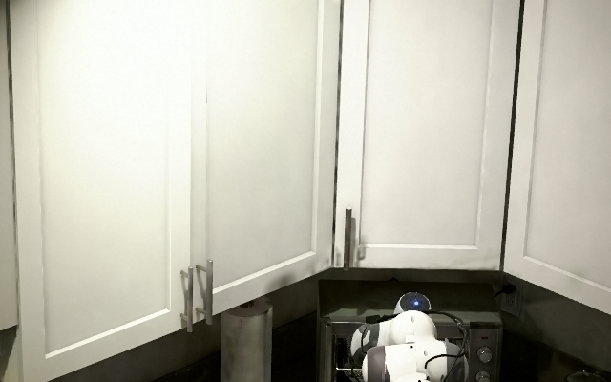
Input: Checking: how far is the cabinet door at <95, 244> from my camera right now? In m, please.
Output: 3.67
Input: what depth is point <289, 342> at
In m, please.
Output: 4.71
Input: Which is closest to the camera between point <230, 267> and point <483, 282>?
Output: point <230, 267>
